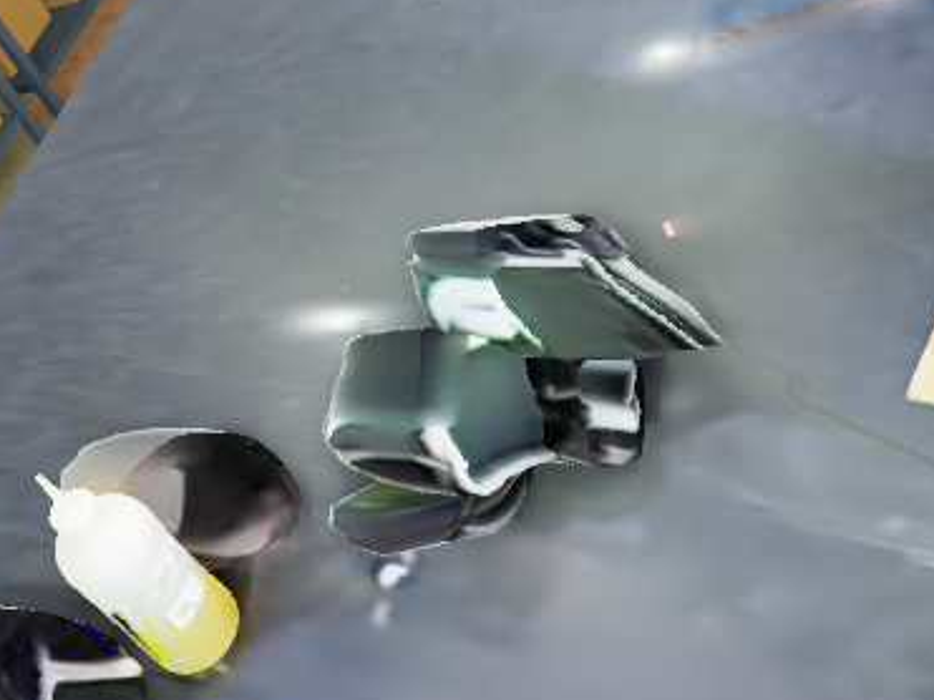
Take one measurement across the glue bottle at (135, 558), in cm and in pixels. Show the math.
Real span ≈ 6.0 cm
Edge pixels: (93, 601), (165, 529)
Apparent span = √((165 - 93)² + (601 - 529)²) = 102 px
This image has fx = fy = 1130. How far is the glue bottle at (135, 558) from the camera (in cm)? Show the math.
Distance = focal length · real span / apparent span = 1130 · 6.0 / 102 = 66.5 cm
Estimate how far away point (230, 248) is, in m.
1.02
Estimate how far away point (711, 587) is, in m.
0.64
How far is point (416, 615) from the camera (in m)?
0.71
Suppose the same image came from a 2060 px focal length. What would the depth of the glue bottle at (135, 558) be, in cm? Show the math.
Distance = focal length · real span / apparent span = 2060 · 6.0 / 102 = 121.2 cm
